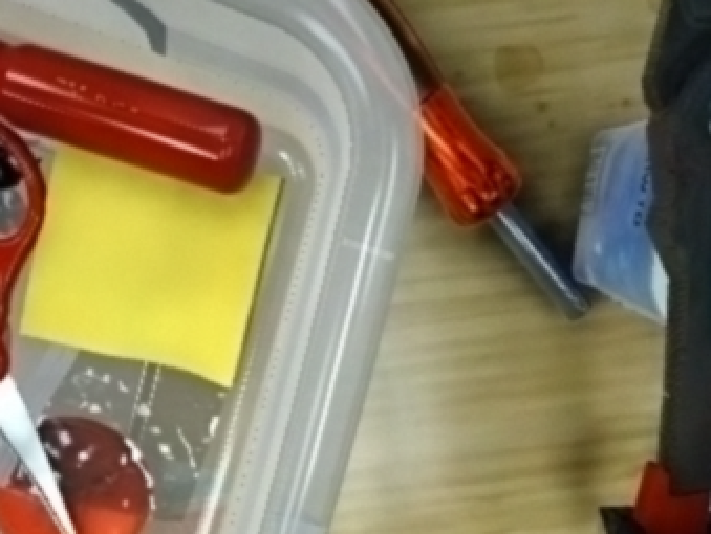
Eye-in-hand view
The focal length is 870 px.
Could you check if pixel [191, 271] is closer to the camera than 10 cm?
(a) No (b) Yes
a
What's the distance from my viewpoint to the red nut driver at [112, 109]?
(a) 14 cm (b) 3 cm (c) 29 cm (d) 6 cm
c
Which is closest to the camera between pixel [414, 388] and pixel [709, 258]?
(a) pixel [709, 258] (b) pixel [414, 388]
a
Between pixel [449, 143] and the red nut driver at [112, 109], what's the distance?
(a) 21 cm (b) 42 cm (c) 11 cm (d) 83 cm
c
